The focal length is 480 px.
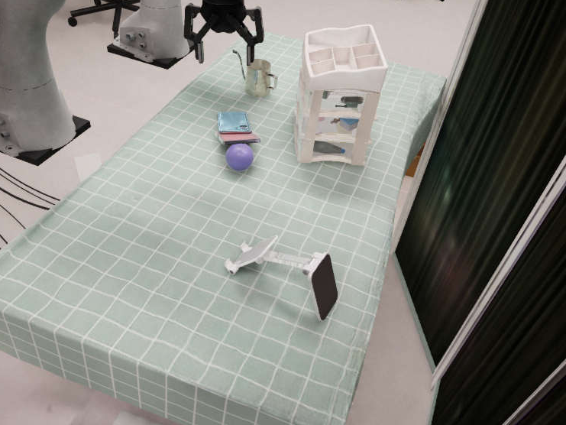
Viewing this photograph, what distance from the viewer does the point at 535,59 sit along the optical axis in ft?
3.411

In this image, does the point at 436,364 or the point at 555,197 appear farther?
the point at 436,364

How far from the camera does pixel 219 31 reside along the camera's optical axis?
34.77 inches

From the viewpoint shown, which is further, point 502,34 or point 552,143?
point 502,34

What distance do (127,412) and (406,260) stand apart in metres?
1.062

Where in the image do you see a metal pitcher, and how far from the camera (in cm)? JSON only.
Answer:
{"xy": [257, 84], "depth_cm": 126.0}

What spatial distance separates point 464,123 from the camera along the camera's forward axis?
1.345 m

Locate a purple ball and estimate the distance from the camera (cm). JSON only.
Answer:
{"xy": [238, 158], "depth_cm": 101.4}

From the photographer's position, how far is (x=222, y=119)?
45.24 inches

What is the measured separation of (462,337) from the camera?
1.312 m

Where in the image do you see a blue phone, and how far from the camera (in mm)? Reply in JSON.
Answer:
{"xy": [237, 120], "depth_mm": 1147}

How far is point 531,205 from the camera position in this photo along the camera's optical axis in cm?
106.2

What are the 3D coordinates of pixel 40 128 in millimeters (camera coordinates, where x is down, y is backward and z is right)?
(-175, -1004, -509)

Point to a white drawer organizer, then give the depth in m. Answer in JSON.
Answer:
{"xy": [354, 89], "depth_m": 0.974}

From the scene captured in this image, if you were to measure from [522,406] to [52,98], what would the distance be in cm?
102.2

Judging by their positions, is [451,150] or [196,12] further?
[451,150]

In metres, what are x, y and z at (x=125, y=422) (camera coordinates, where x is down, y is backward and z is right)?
(0.581, -1.327, -0.436)

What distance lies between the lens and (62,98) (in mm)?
1050

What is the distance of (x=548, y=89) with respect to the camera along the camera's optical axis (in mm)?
1000

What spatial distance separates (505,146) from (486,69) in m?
0.222

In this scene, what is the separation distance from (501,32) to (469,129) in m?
0.261
